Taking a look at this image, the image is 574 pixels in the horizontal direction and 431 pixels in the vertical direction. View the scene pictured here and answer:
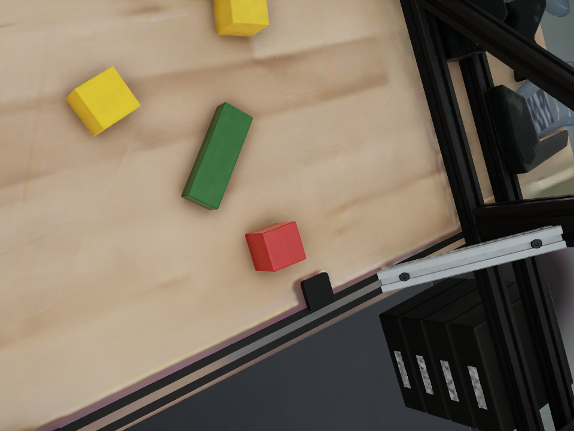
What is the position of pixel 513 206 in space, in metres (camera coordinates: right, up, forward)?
(0.197, 0.008, 0.528)

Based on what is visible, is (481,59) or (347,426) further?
(347,426)

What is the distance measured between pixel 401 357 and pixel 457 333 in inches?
4.33

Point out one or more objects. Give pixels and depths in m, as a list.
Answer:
- green long block (211, 187): 0.445 m
- yellow cube (103, 88): 0.397 m
- red cube (269, 252): 0.449 m

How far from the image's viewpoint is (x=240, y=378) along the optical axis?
1439 millimetres

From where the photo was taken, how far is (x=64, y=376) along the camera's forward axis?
40.4 centimetres

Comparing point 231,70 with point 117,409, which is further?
point 231,70

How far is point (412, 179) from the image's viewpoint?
561 millimetres

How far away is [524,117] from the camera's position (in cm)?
59.2

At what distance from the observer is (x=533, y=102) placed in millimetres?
629

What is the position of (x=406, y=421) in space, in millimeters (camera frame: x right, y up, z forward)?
(329, -564, 1682)

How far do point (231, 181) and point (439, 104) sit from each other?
218mm

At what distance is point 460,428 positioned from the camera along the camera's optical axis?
5.846 ft

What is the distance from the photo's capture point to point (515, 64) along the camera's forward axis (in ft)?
1.585

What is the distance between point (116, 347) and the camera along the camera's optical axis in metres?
0.421

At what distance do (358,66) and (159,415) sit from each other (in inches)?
40.80

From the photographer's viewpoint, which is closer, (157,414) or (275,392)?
(157,414)

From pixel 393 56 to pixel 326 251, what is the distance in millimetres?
192
